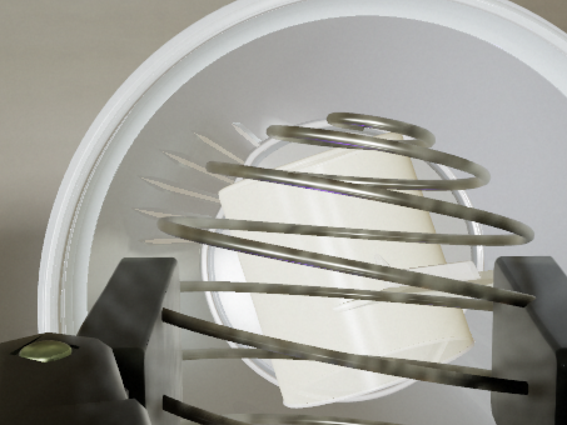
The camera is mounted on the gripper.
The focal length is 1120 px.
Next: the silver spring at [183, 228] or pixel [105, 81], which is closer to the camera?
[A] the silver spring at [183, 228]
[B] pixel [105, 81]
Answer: A
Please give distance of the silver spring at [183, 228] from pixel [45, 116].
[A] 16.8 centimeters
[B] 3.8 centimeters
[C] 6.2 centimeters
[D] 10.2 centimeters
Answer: A
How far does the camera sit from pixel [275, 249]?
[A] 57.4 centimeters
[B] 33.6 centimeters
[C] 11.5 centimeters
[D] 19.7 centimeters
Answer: C
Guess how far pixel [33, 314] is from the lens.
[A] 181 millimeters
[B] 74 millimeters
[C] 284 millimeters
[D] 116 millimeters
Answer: C
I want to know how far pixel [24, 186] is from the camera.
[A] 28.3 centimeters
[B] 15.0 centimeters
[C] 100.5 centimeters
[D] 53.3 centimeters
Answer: A
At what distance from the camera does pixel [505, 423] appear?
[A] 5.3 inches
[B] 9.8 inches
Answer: A
